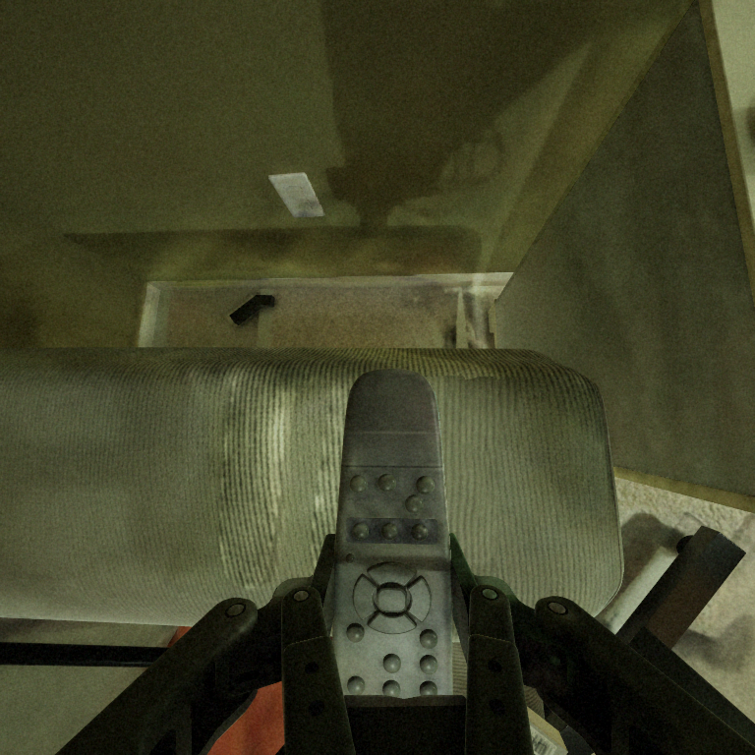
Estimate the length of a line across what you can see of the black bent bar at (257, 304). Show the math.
Actual span: about 15.6 cm
Edge pixels: (231, 318), (273, 296)
Apparent span = sqrt((273 - 231)^2 + (318 - 296)^2) = 47 px
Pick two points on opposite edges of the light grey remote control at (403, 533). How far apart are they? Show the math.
Actual span: about 4.3 cm
Edge pixels: (335, 533), (448, 534)
Apparent span = sqrt((448 - 335)^2 + (534 - 533)^2) = 113 px
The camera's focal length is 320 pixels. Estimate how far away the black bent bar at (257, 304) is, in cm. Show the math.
Distance from the camera = focal length * actual span / apparent span = 320 * 15.6 / 47 = 106.2 cm
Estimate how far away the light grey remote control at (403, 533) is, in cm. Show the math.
Distance from the camera = focal length * actual span / apparent span = 320 * 4.3 / 113 = 12.2 cm
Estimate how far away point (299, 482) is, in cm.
27.2
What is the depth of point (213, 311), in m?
1.086
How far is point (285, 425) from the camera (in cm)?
28.2
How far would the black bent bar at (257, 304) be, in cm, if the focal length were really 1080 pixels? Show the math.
Distance from the camera = focal length * actual span / apparent span = 1080 * 15.6 / 47 = 358.5 cm
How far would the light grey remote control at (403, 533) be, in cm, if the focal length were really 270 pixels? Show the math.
Distance from the camera = focal length * actual span / apparent span = 270 * 4.3 / 113 = 10.3 cm
